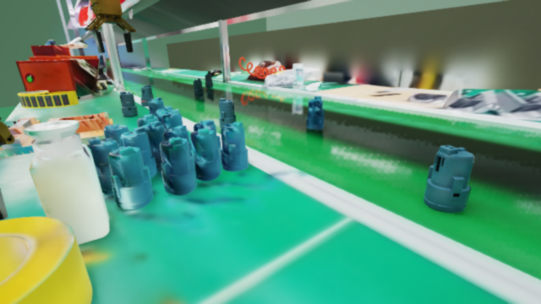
Of the yellow label roll at pixel <46, 100> and the blue cylinder at pixel <444, 182>, the one in front from the camera's view is the blue cylinder.
The additional distance from the camera to the spot at pixel <28, 66>, beyond the white bottle at pixel <68, 187>, is 90.4 centimetres.
Going straight from the yellow label roll at pixel <46, 100> to the white bottle at pixel <68, 187> covers 105.5 centimetres.
Measured from the camera, the spot at pixel <149, 190> is 34.4 centimetres away.
Between the spot at pixel <77, 44> and the spot at pixel <2, 262>, the more distant from the lens is the spot at pixel <77, 44>.
Of the two, the spot at pixel <79, 272> and the spot at pixel <51, 100>, the farther is the spot at pixel <51, 100>.
